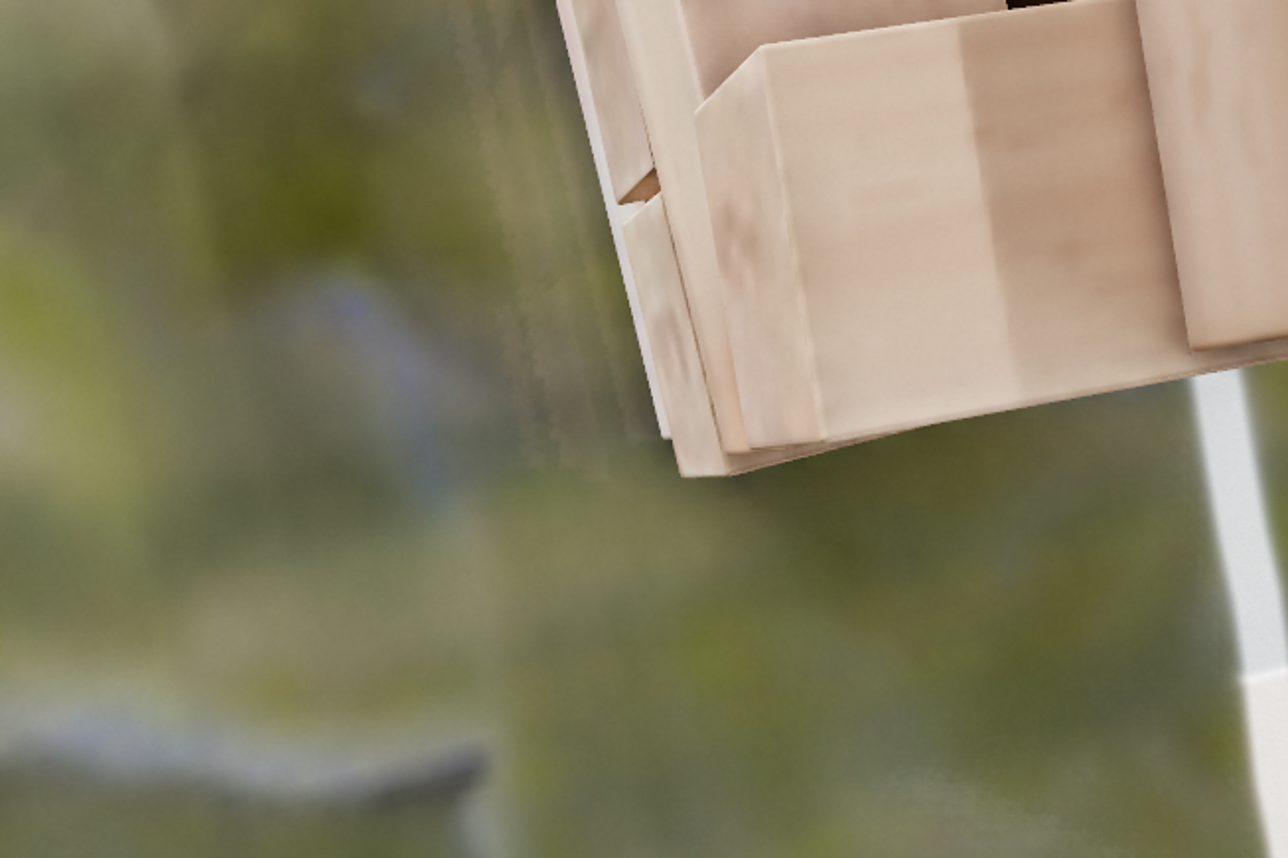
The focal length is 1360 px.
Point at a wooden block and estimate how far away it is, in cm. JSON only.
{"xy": [1028, 168], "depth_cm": 8.3}
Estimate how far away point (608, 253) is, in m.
0.141
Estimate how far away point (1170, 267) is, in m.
0.085
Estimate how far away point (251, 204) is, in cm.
13.6
